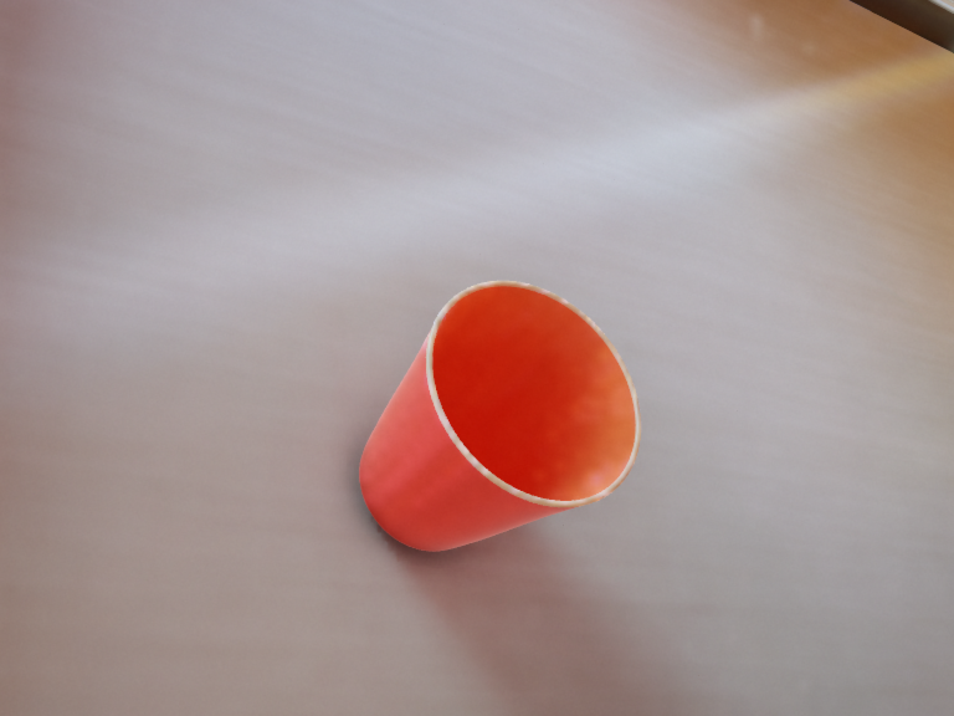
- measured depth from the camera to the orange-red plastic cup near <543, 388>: 328 millimeters
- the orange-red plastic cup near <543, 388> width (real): 93 millimeters
